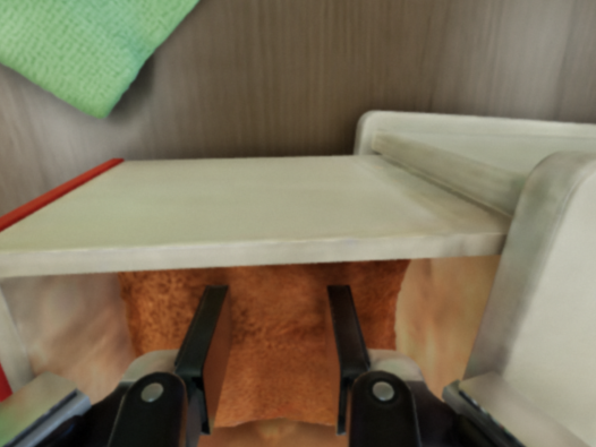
the spot at (252, 422) depth from viewpoint ... 15.2cm
depth at the spot at (329, 297) ... 10.3cm
more distant: the spot at (490, 228) or the spot at (289, 298) ... the spot at (289, 298)
the spot at (159, 234) depth (from camera) ... 7.3cm
depth at the spot at (162, 140) ... 14.6cm
the spot at (376, 266) depth ... 10.9cm
